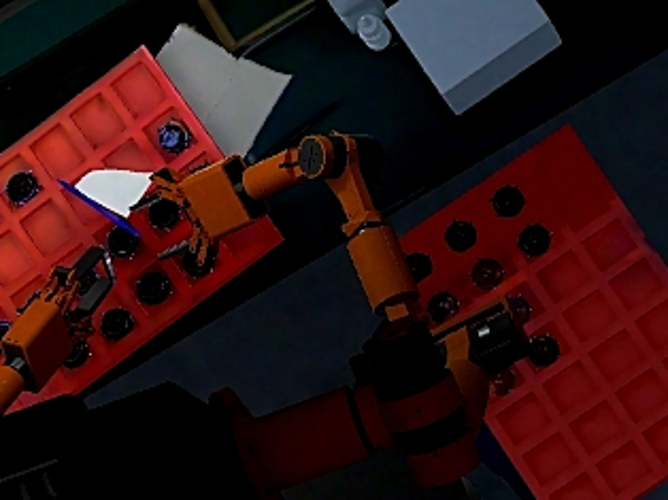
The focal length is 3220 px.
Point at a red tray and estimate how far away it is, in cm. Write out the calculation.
Pixel: (624, 426)
Opposite edges: (470, 190), (667, 480)
Size in the image = √((667 - 470)² + (480 - 190)²) = 351 px
Real size ≈ 49.9 cm
Distance from the camera = focal length · real size / size in the image = 3220 · 49.9 / 351 = 457.8 cm
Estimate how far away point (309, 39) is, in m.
4.294
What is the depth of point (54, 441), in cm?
321.7
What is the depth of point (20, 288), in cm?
426.2
